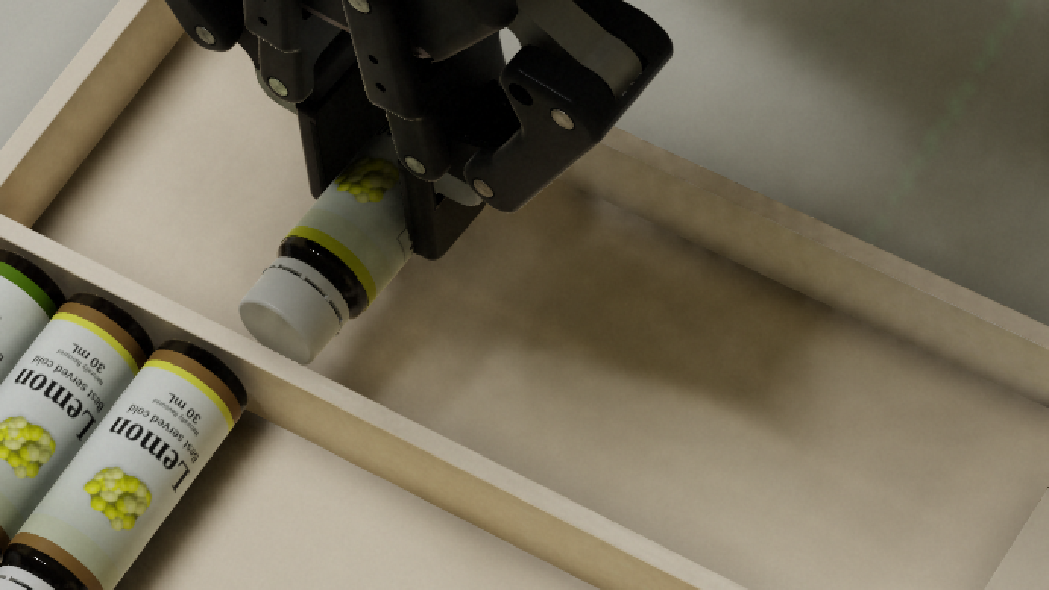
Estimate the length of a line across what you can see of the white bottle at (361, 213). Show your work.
Physical size ~ 2.3 cm
Endpoints: (329, 186), (411, 256)
Size in pixels = sqrt((411 - 329)**2 + (256 - 186)**2) = 108 px
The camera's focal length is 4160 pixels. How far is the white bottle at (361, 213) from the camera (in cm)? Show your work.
Distance from the camera = focal length * physical size / size in pixels = 4160 * 2.3 / 108 = 88.6 cm
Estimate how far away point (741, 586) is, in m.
0.85
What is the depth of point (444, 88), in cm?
84.8
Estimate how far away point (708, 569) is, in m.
0.85
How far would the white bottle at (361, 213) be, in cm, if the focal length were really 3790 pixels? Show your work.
Distance from the camera = focal length * physical size / size in pixels = 3790 * 2.3 / 108 = 80.7 cm
